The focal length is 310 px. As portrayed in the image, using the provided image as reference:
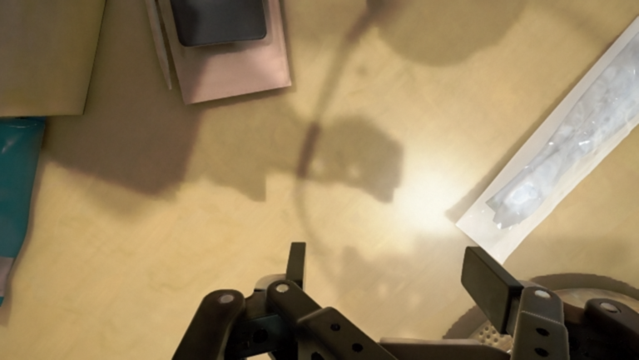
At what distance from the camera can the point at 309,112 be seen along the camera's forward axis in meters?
0.202

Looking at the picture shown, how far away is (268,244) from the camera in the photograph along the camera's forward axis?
0.733 ft

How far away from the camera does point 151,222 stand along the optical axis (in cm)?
21.8

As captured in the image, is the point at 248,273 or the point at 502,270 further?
the point at 248,273

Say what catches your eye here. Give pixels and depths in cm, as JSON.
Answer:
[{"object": "long white package", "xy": [568, 150], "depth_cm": 19.2}]

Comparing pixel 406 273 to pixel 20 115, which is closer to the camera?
pixel 20 115

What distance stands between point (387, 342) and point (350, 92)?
15.1 centimetres

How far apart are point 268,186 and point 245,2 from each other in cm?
11.2

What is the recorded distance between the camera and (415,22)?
0.622ft

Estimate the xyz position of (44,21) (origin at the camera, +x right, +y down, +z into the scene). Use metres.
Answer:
(-0.136, -0.079, 0.152)

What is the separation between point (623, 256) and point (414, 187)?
6.66 inches

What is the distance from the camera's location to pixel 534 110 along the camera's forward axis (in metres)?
0.203

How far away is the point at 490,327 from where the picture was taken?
0.768ft

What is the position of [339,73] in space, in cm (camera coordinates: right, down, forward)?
(1.3, -6.8, 19.6)

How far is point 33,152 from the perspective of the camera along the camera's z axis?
0.654 ft

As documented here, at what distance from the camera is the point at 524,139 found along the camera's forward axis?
207 millimetres

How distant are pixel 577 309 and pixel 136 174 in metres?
0.246

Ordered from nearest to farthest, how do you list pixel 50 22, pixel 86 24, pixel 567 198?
1. pixel 50 22
2. pixel 86 24
3. pixel 567 198
